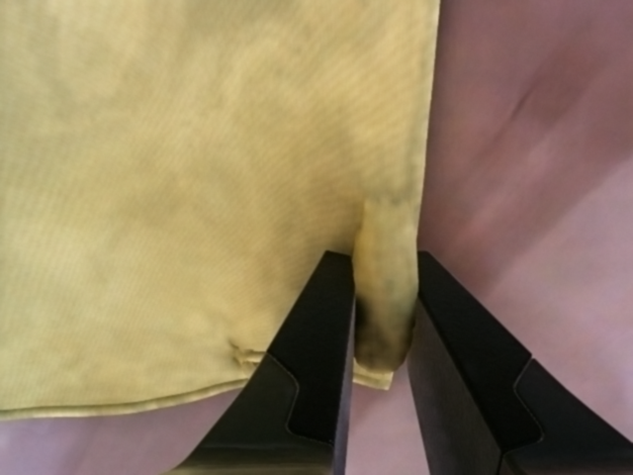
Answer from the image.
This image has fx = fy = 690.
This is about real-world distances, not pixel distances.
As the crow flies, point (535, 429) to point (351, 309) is 0.033 m.
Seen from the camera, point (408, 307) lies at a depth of 0.104 m.
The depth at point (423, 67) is 0.097 m.
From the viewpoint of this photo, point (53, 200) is 0.117 m away.
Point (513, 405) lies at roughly 0.081 m from the camera.
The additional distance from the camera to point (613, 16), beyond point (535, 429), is 0.026 m.
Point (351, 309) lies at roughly 0.101 m from the camera.
